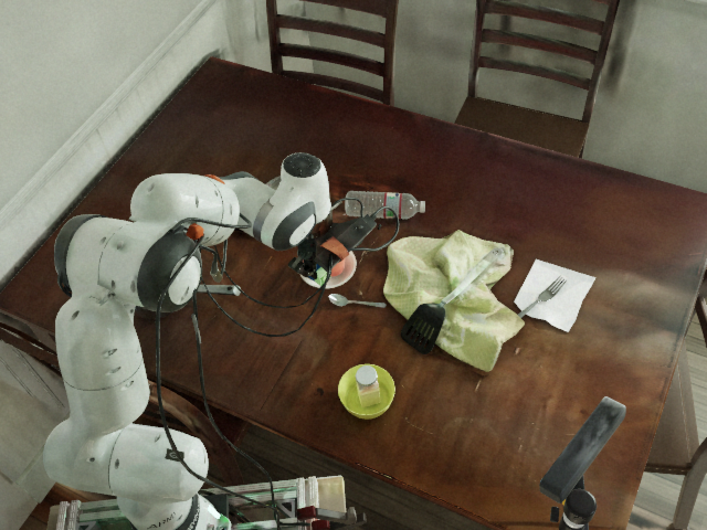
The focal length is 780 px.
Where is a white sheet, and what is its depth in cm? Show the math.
Pixel: (560, 304)
Endpoints: (525, 279), (580, 305)
Apparent span = √((580 − 525)² + (305 − 279)²) = 61 px
Real span ≈ 13.8 cm
Depth = focal length × real span ÷ apparent span = 780 × 13.8 ÷ 61 = 176.5 cm
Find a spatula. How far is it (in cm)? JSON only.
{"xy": [431, 316], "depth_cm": 172.3}
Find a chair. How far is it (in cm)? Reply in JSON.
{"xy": [377, 8], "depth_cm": 227.5}
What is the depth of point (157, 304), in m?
1.034
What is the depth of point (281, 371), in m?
1.735
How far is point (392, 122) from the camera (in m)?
2.174
